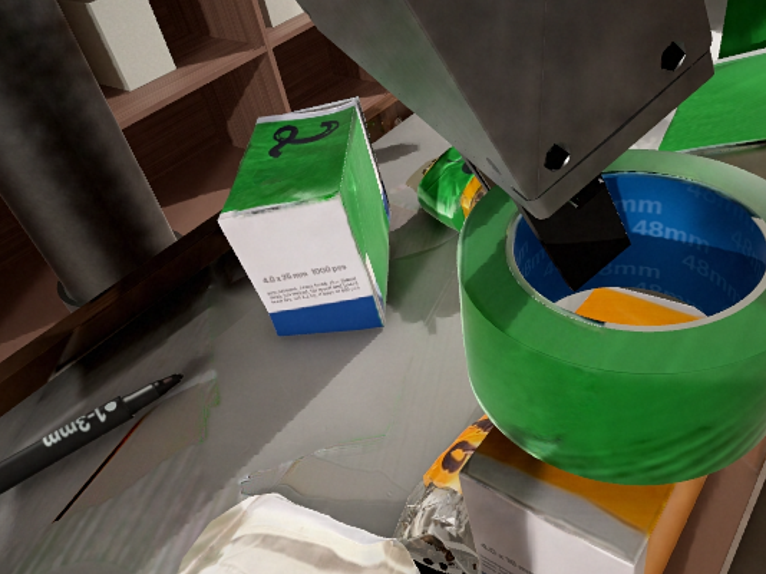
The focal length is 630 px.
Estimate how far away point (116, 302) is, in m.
0.440
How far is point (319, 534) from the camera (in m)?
0.300
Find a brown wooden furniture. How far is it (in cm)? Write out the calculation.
Location: (124, 294)
Endpoints: (90, 300), (114, 333)
Apparent span = sqrt((114 - 90)^2 + (333 - 300)^2) = 41 px
Actual span: about 2.8 cm
Depth = focal length * actual span / apparent span = 630 * 2.8 / 41 = 43.0 cm
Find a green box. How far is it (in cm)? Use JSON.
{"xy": [309, 171], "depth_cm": 37.9}
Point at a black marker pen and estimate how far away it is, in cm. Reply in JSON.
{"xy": [38, 452], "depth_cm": 35.3}
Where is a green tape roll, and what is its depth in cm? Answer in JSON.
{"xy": [542, 373], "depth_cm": 16.3}
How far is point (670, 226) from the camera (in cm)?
21.6
